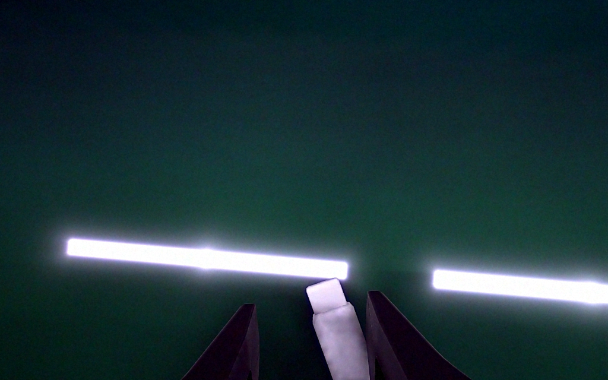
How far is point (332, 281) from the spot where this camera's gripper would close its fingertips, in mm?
10

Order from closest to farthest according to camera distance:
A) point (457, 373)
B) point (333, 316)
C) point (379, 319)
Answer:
point (457, 373)
point (379, 319)
point (333, 316)

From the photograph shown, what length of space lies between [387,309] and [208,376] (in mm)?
38

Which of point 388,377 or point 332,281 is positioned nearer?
point 388,377

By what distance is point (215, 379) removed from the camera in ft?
0.248

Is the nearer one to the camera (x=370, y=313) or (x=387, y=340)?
(x=387, y=340)

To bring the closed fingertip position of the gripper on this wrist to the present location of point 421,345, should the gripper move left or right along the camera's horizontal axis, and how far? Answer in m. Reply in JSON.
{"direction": "right", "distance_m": 0.018}

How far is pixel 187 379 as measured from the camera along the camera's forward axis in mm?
76

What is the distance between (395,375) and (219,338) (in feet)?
0.110

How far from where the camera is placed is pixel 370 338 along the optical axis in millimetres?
104

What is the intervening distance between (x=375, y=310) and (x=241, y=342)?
2.7cm

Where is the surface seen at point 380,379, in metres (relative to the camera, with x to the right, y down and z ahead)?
(0.016, 0.039, 0.097)

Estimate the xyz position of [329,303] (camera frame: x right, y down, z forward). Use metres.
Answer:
(0.006, 0.027, 0.112)

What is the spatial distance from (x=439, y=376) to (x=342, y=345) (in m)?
0.044

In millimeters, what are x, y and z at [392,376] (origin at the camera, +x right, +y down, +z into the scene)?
(15, 32, 80)

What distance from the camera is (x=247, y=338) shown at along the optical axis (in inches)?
3.72

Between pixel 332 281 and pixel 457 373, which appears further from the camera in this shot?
pixel 332 281

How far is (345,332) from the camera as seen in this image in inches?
4.36

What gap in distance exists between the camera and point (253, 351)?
0.341ft

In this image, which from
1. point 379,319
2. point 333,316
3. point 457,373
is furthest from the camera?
point 333,316

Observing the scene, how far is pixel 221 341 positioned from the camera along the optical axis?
0.292ft

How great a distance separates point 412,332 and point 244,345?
3.2cm

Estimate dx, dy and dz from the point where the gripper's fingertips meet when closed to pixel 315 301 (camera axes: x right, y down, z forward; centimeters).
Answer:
(0.1, -0.4, 0.0)

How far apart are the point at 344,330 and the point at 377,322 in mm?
21

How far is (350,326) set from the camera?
111mm

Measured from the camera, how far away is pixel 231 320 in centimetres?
9.8
